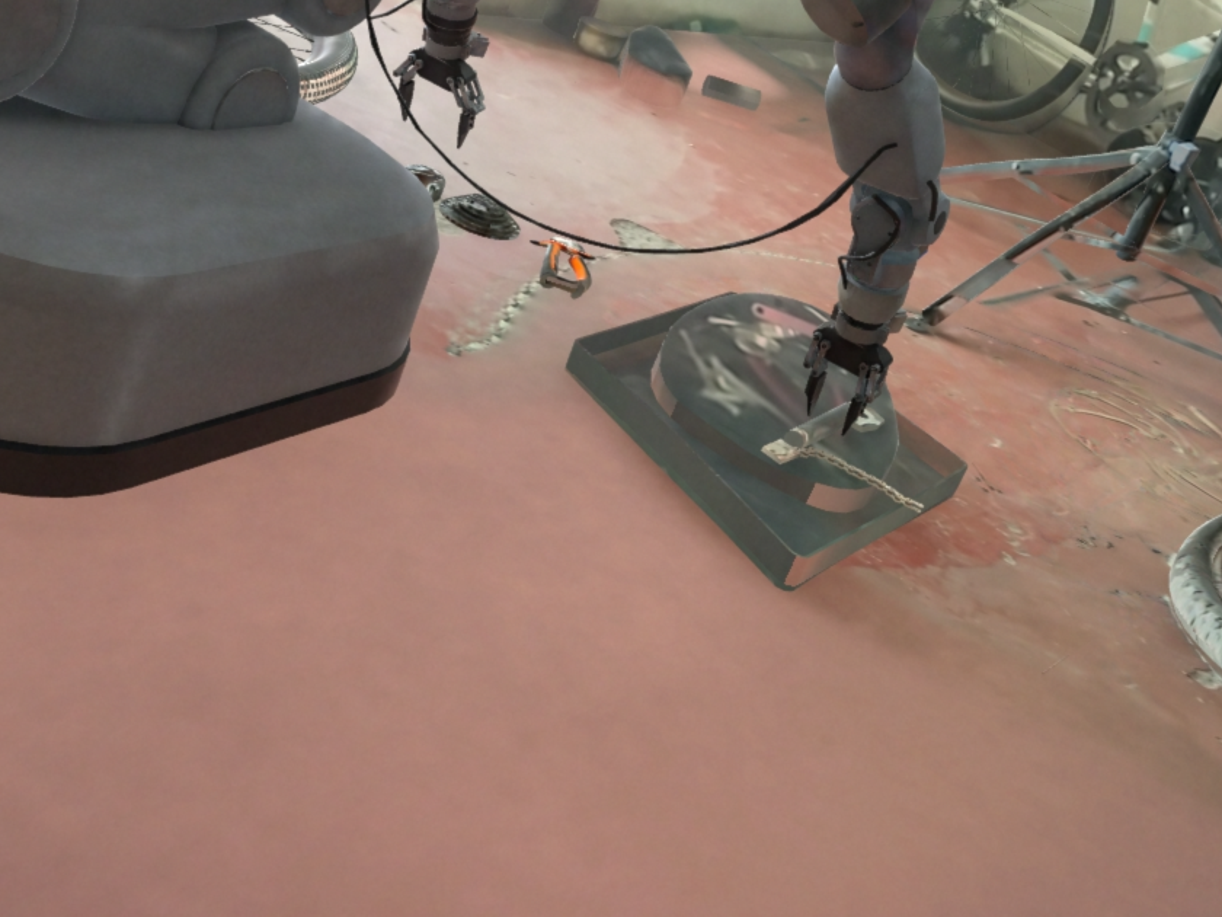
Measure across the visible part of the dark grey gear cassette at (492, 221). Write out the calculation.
Real span ≈ 11.9 cm
Opposite edges: (445, 198), (519, 234)
Span in pixels = √((519 − 445)² + (234 − 198)²) = 82 px
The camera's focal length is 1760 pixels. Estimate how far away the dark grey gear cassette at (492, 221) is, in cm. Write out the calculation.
Distance = focal length × real span ÷ span in pixels = 1760 × 11.9 ÷ 82 = 255.4 cm
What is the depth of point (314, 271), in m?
1.529
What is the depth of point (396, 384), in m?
1.754
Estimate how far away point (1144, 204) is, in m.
2.988
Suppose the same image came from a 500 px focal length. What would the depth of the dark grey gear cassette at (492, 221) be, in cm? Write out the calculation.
Distance = focal length × real span ÷ span in pixels = 500 × 11.9 ÷ 82 = 72.6 cm
